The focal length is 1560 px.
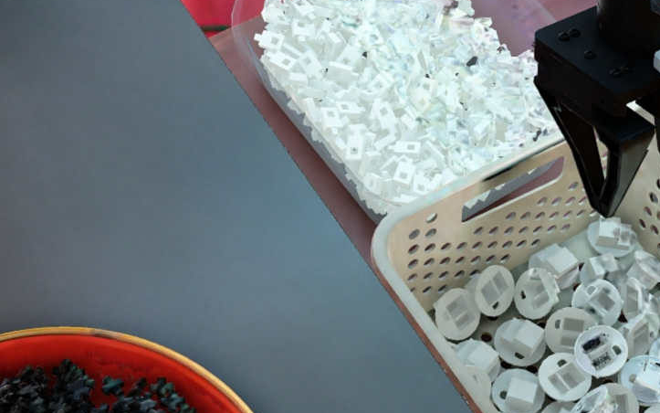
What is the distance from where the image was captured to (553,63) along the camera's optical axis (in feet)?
2.413

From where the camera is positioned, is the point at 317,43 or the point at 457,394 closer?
the point at 457,394

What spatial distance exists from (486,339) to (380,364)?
0.257 metres

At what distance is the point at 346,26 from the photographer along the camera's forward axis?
3.542 feet

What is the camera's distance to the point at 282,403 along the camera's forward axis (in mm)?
752

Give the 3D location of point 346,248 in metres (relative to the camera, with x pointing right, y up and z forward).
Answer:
(0.008, -0.021, 0.799)

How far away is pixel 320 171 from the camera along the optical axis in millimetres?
1076

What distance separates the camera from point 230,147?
830 mm

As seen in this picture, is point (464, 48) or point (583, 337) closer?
point (583, 337)

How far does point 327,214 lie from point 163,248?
8.6cm

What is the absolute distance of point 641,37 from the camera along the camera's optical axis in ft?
2.345

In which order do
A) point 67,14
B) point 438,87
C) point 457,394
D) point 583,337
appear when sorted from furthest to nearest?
point 438,87 → point 583,337 → point 67,14 → point 457,394

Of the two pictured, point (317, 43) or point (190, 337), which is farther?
point (317, 43)

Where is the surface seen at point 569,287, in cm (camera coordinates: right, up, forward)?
(15.8, -5.3, 103.0)

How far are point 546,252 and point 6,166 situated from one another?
1.252 feet

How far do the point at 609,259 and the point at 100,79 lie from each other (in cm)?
36.7

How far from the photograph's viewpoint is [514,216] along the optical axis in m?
0.987

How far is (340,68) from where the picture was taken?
3.471 feet

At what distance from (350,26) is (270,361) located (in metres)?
0.380

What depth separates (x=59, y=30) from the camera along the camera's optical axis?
0.869 m

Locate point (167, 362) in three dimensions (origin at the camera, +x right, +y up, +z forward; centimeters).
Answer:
(-7.6, -7.3, 73.3)

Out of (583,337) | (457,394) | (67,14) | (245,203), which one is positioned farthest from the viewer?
(583,337)

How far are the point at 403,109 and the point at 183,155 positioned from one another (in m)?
0.270
